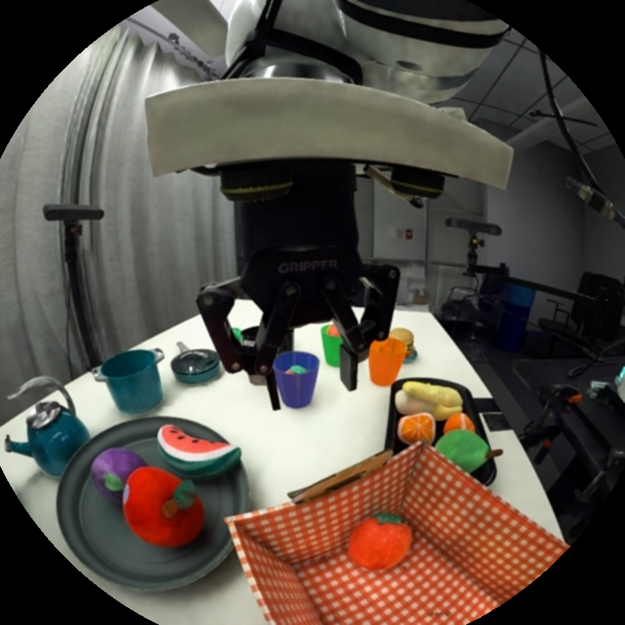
### How far does the teal pot at <121, 380> lie from the point of view of this shot?
Roughly 29 centimeters

### How far does the red plush apple at <176, 516> lie from the point of view of this shot?
Roughly 13 centimeters

### How far does the spot at pixel <292, 214> lie from the point of view of this shot?
Roughly 11 centimeters

### How far does the spot at pixel <159, 207> lie from the point of view of this shot?
Roughly 104 centimeters

### How far does the red watermelon slice at <203, 463> lie from the point of view of this shot?
Roughly 20 centimeters

### How far does the teal kettle at <72, 439> lie from the point of view of this shot?
Roughly 18 centimeters

